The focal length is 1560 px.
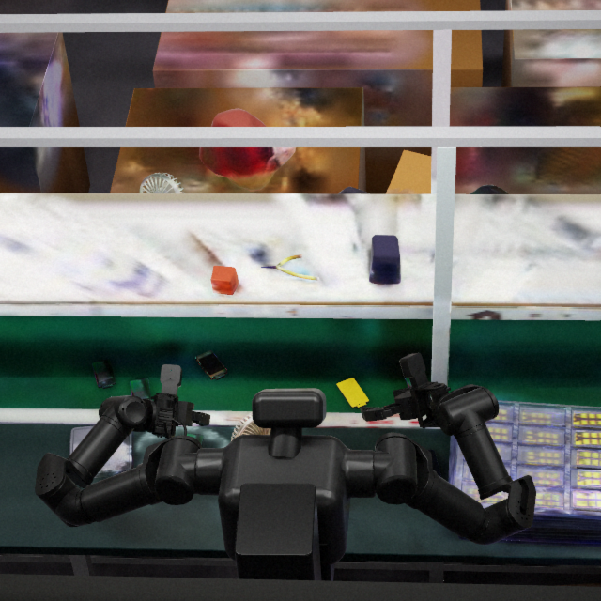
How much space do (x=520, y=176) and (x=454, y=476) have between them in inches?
52.63

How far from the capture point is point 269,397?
322.1cm

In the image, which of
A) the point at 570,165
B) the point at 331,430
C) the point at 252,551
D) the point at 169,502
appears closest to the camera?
the point at 252,551

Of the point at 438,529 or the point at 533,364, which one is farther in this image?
the point at 533,364

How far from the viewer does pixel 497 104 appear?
498.9cm

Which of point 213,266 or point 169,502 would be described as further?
point 213,266

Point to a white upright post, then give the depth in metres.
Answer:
(444, 179), 3.386 metres

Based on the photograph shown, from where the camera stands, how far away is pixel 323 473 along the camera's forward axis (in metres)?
3.19

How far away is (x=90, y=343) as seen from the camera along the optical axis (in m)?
4.22

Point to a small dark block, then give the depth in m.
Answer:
[388,274], 3.737 m

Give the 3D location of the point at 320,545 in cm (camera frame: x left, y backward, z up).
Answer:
(-4.2, -320.9, -50.4)

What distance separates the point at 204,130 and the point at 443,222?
57.1cm

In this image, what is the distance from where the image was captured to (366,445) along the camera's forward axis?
3.92 m

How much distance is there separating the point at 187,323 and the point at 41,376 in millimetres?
420

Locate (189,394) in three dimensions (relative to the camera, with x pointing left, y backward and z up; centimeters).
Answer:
(29.1, -406.8, -24.7)

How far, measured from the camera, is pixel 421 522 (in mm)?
3734

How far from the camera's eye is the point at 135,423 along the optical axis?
3.54 meters

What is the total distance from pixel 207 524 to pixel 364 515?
1.253 feet

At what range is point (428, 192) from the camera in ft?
13.68
